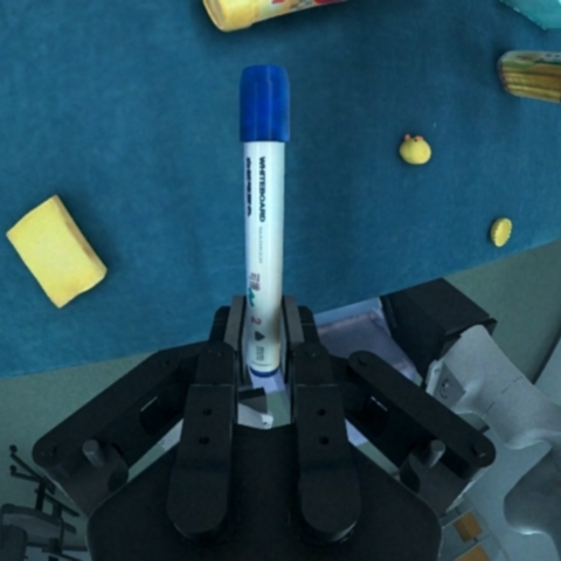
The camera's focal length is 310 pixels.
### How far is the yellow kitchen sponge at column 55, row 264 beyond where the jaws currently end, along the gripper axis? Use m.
Roughly 0.110 meters ahead of the tips.

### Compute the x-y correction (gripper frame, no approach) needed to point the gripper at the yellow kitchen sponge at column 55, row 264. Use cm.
Move the gripper 19.9 centimeters to the left and 1.9 centimeters down.

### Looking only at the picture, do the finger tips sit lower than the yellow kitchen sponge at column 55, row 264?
Yes.

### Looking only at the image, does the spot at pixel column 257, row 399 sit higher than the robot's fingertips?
No.

